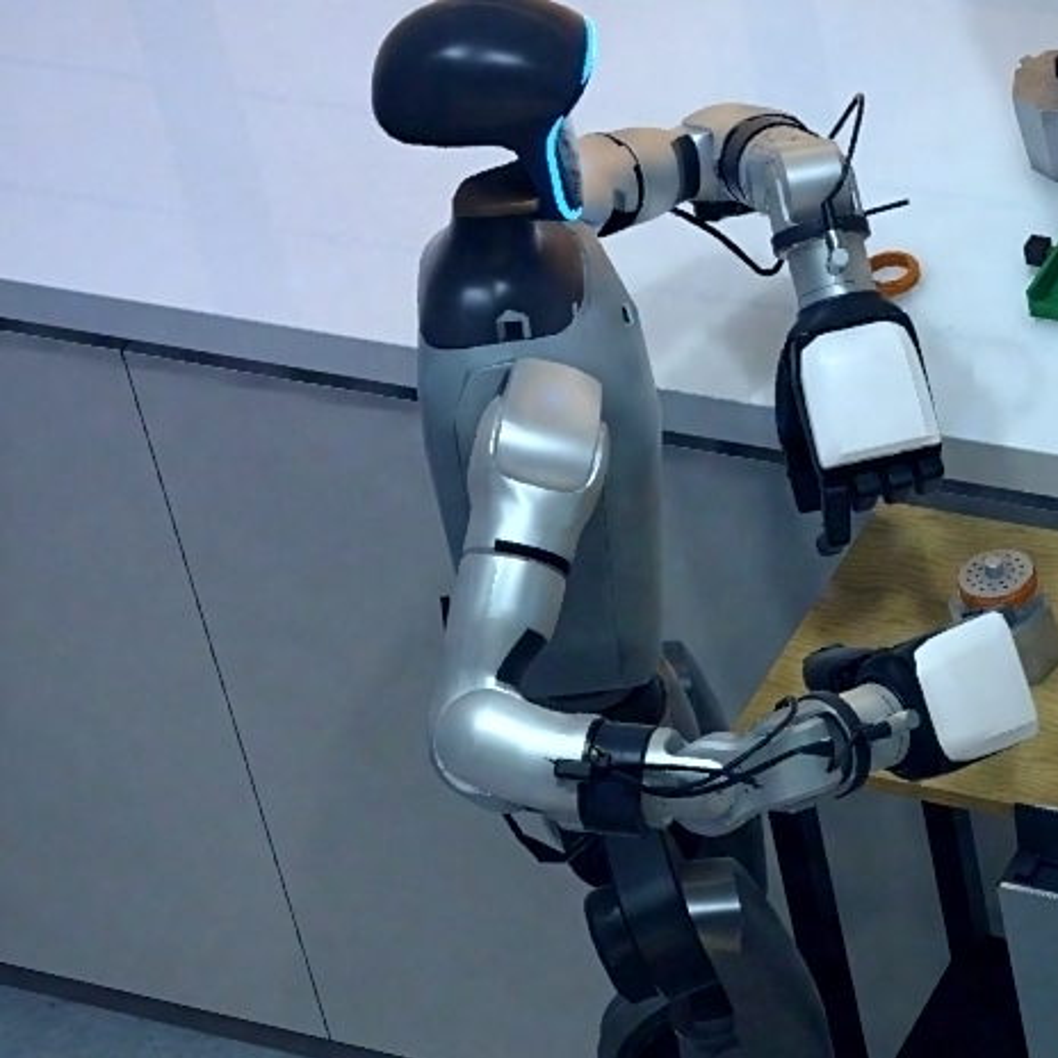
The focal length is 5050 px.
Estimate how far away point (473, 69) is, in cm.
305.1
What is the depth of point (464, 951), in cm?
409.2
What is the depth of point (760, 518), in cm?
360.0
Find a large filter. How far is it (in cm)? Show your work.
Position in the image: (983, 573)
Edge pixels: (957, 574), (1032, 574)
Apparent size = 1032 − 957 = 75 px
Physical size ≈ 5.1 cm
Depth = focal length × physical size / apparent size = 5050 × 5.1 / 75 = 343.4 cm
